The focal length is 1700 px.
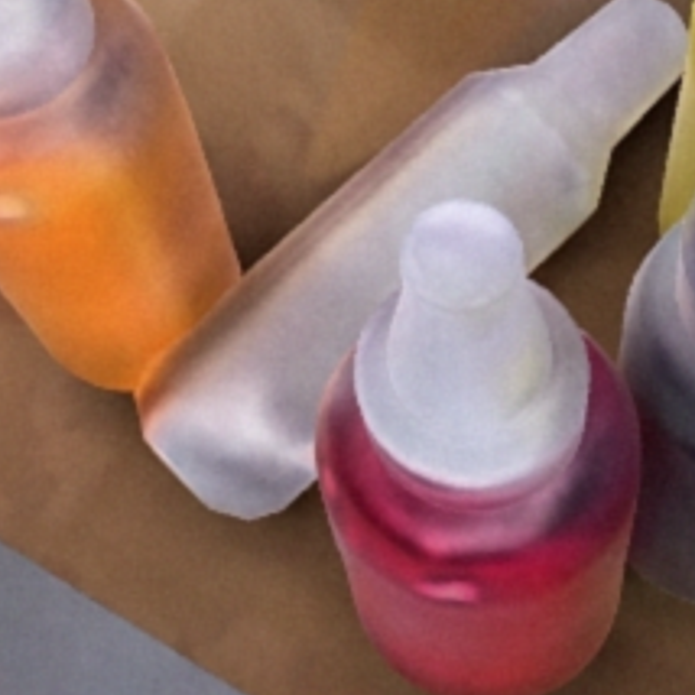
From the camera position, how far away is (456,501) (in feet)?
0.510

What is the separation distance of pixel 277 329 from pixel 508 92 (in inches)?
1.80

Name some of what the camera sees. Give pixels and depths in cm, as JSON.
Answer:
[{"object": "orange paint bottle", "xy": [40, 209], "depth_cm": 18.7}]

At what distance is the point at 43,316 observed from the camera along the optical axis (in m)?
0.217

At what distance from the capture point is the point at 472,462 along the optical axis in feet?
0.486

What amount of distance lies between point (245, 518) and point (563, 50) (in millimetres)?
79

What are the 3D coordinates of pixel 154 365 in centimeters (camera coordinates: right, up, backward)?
(-2.5, -0.2, -22.6)

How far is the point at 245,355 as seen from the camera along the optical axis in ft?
0.722

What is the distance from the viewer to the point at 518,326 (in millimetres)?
135

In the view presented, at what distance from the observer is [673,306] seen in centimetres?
17.0

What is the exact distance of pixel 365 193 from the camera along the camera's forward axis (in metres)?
0.228

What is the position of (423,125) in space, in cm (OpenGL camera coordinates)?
(1.1, 3.1, -23.4)

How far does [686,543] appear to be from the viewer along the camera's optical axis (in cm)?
19.9

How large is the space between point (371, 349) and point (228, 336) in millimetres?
72
